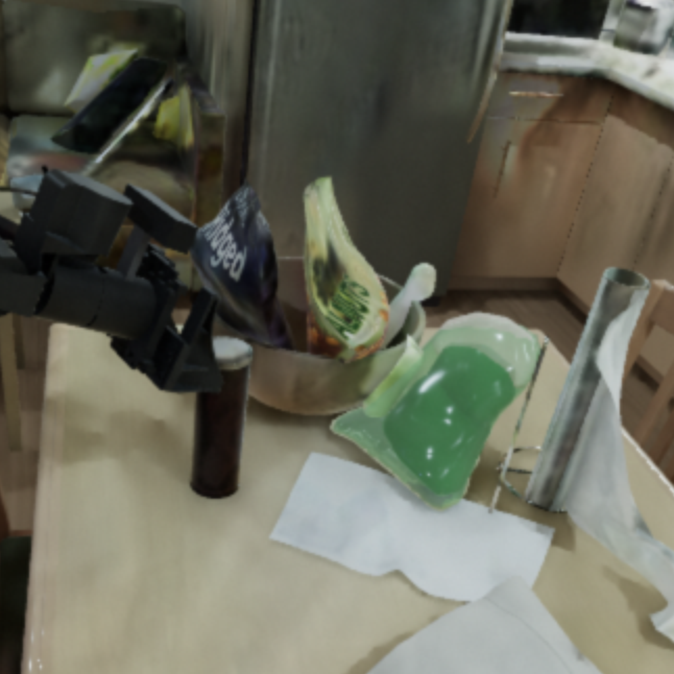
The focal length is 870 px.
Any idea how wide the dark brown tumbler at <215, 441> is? 2 inches
